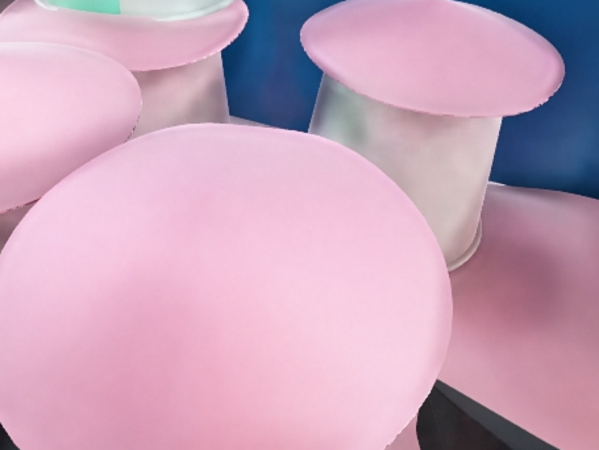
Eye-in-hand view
Prompt: In this picture, how far from the camera is the pink topped white cup located at (x=200, y=367)? Tell me briefly.
Response: Roughly 0.069 m from the viewpoint.

Prompt: The point at (x=37, y=230) vs the point at (x=453, y=171), which is nearer the lens? Answer in a sentence.
Response: The point at (x=37, y=230) is closest.

Prompt: Looking at this photo, is the point at (x=382, y=241) or the point at (x=91, y=396) farther from where the picture was taken? Answer in a sentence.
Response: The point at (x=382, y=241) is the more distant one.

Prompt: Is the point at (x=55, y=278) less than 0.2 m out from the lens? True or false?
Response: True.

Prompt: The point at (x=263, y=417) closer than 0.04 m to the lens? True or false?
Response: False.

Prompt: I'd like the distance from the camera to the point at (x=299, y=269). Tell me briefly.
Response: Estimated at 0.079 m.

